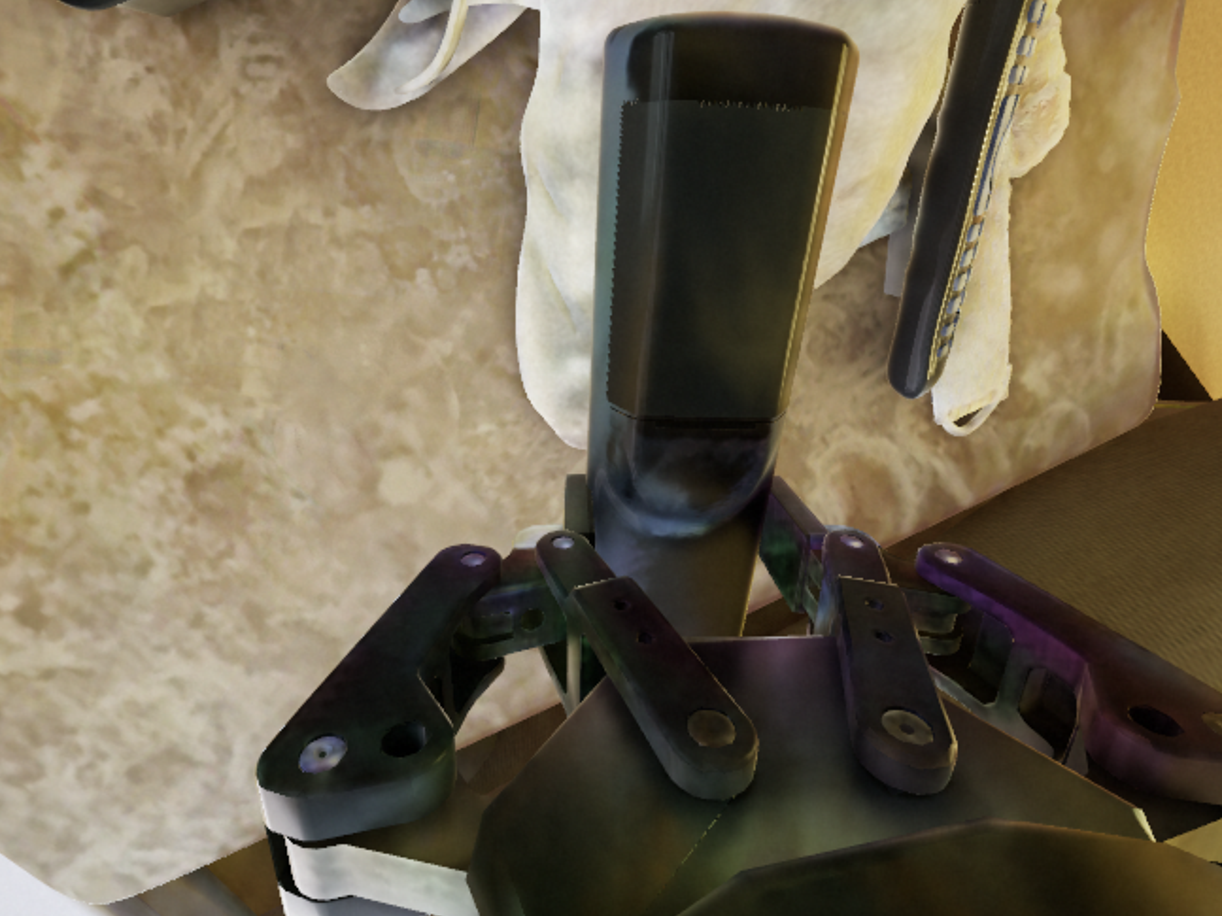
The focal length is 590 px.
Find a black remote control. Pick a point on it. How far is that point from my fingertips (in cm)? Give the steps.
Where the fingertips would meet: pixel (669, 501), depth ≈ 17.5 cm
Black remote control: pixel (949, 231), depth ≈ 22.9 cm
Forward = object depth − fingertip depth = 22.9 − 17.5 = 5.4 cm
Right of the fingertips ≈ 11.6 cm
Down from the fingertips ≈ -9.9 cm
Straight-line distance = √(forward² + right² + down²) = √(5.4² + 11.6² + (-9.9)²) = 16.2 cm
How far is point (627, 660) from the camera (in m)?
0.084
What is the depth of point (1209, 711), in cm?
8.4
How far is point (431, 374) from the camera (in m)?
0.245
